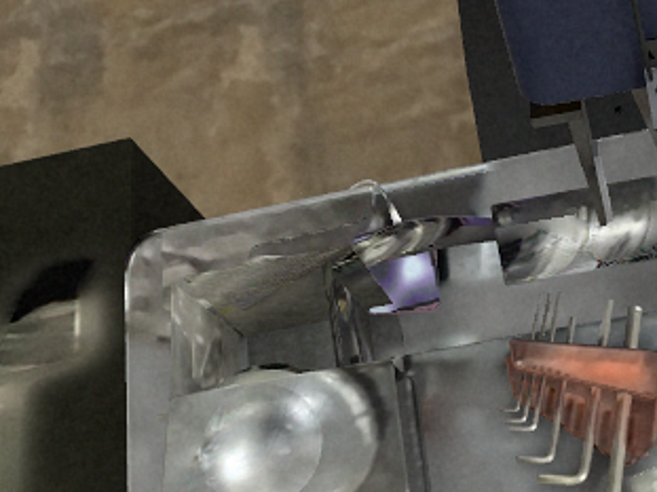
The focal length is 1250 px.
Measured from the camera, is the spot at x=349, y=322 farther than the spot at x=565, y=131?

No

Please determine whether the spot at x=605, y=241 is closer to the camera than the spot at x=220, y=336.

Yes

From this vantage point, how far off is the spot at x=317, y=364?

Approx. 118.1 cm

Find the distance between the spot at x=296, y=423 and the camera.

Approx. 87.6 cm

